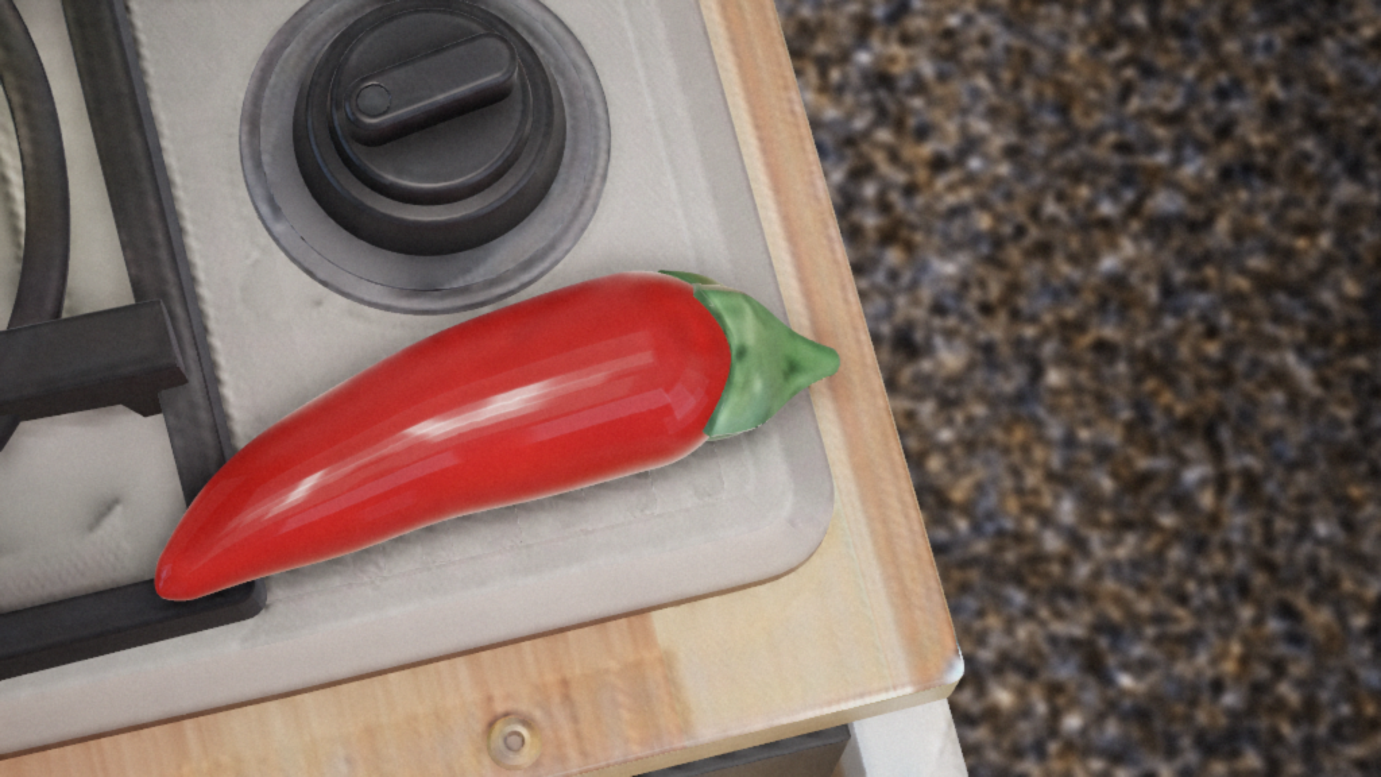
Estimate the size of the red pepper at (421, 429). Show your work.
True size ≈ 8.0 cm
Edge pixels: (198, 493), (788, 326)
Apparent size = √((788 - 198)² + (493 - 326)²) = 613 px
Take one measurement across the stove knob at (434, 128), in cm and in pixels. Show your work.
True size ≈ 3.6 cm
Edge pixels: (292, 128), (566, 128)
Apparent size = 566 - 292 = 274 px
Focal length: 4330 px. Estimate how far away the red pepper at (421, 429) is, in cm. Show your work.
Depth = focal length · true size / apparent size = 4330 · 8.0 / 613 = 56.5 cm
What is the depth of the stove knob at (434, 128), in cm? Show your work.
Depth = focal length · true size / apparent size = 4330 · 3.6 / 274 = 56.9 cm
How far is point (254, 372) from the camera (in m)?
0.573
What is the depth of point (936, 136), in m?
1.168
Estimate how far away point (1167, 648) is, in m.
1.131
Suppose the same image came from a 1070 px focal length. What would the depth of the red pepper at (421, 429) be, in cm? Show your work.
Depth = focal length · true size / apparent size = 1070 · 8.0 / 613 = 14.0 cm
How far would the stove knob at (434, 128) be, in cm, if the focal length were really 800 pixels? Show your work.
Depth = focal length · true size / apparent size = 800 · 3.6 / 274 = 10.5 cm
